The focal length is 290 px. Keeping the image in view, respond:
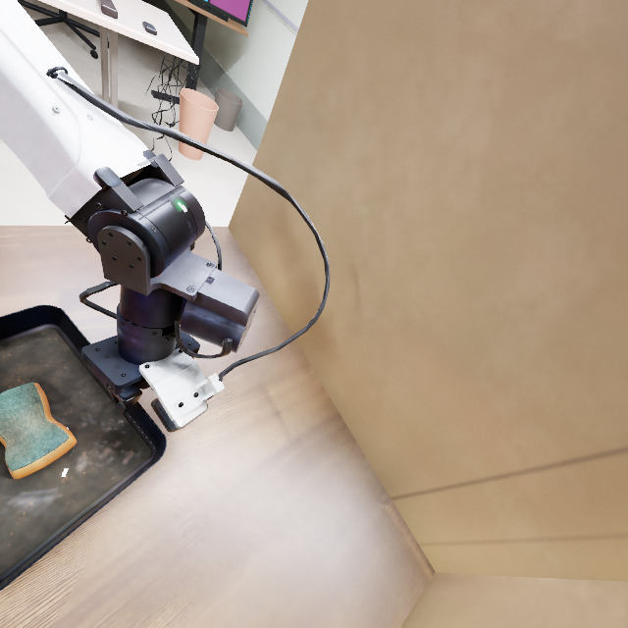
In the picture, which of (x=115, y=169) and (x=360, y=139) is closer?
(x=115, y=169)

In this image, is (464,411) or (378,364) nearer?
(464,411)

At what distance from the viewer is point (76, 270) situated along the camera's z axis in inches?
18.98

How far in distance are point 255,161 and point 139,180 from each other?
0.42m

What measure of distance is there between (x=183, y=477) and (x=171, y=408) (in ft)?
0.52

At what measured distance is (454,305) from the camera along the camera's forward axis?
1.177 ft

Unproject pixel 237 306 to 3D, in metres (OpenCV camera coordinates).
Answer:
(-0.069, -0.007, 0.258)

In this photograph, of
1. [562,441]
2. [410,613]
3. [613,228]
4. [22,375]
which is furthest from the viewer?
[410,613]

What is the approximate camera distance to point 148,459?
1.211 ft

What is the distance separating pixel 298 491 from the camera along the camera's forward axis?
0.44 m

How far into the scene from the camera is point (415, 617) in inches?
15.67

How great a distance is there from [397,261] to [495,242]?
0.395 ft

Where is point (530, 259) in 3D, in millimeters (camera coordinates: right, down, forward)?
(223, -56, 295)

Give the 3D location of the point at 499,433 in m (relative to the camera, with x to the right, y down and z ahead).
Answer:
(0.227, 0.146, 0.349)

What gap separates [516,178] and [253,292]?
290 mm

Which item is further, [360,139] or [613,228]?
[360,139]

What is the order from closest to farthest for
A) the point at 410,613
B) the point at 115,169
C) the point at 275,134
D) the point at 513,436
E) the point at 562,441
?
the point at 115,169
the point at 562,441
the point at 513,436
the point at 410,613
the point at 275,134

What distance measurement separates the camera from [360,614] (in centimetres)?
38.3

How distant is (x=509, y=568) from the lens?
0.37m

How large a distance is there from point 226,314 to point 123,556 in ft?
0.99

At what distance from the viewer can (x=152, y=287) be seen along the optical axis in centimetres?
23.8

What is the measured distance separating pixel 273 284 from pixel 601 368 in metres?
0.53

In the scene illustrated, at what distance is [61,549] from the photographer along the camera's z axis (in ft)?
0.98
